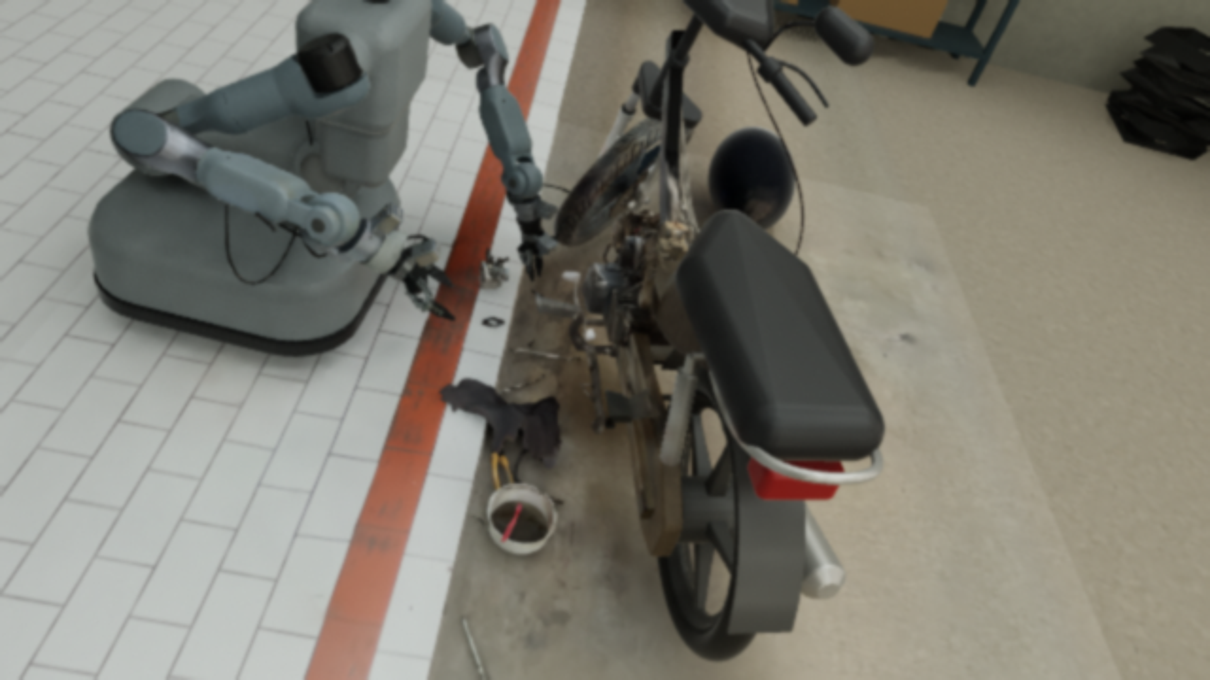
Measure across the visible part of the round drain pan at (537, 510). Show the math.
Actual size ≈ 15.1 cm
Opposite edges: (494, 493), (544, 542)
Apparent size = √((544 − 494)² + (542 − 493)²) = 70 px
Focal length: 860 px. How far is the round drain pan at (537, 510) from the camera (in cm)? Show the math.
Depth = focal length × actual size / apparent size = 860 × 15.1 / 70 = 185.5 cm
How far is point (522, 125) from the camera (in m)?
2.246
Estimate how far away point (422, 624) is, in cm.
161.0
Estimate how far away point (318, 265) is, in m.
1.888
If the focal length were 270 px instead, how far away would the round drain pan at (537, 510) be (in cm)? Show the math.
Depth = focal length × actual size / apparent size = 270 × 15.1 / 70 = 58.2 cm
